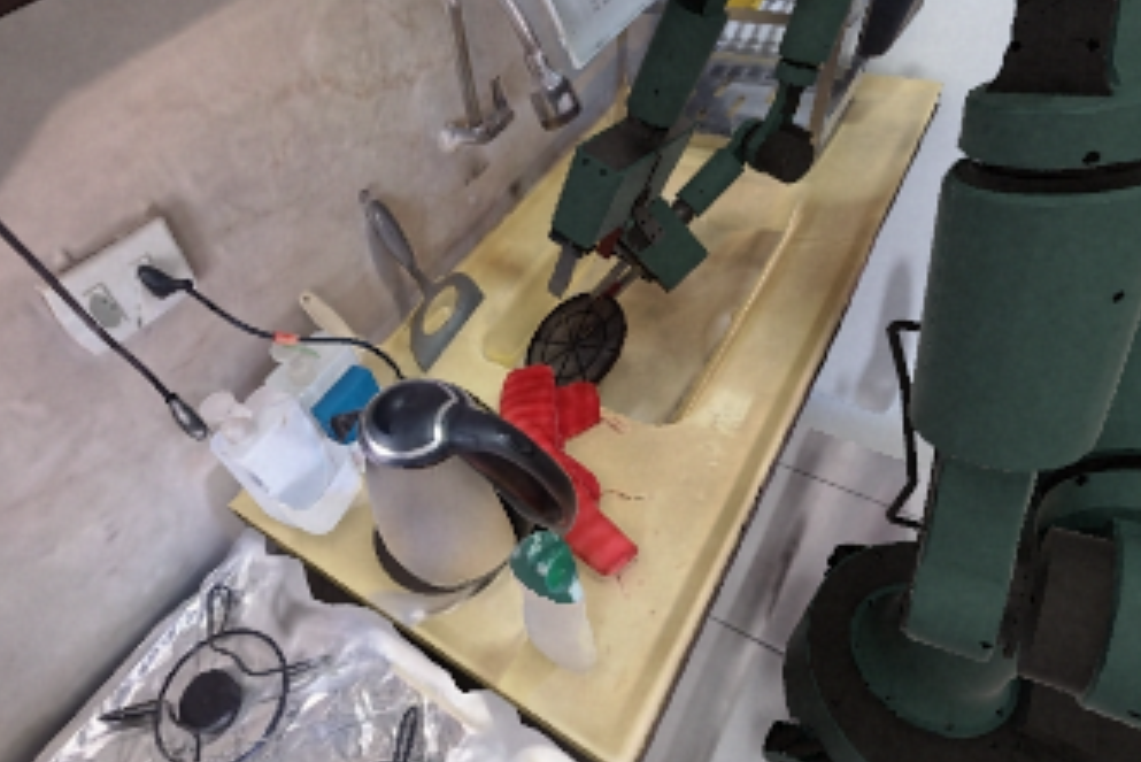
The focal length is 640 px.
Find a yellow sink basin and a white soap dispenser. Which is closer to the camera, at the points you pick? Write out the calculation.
Yellow sink basin: pixel (746, 205), depth ≈ 107.1 cm
White soap dispenser: pixel (253, 443), depth ≈ 64.7 cm
Comparison: 64.7 < 107.1
Closer: white soap dispenser
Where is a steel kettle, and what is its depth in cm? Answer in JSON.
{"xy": [449, 480], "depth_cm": 55.3}
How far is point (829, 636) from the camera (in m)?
1.145
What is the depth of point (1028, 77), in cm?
20.7
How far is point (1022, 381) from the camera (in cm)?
23.6
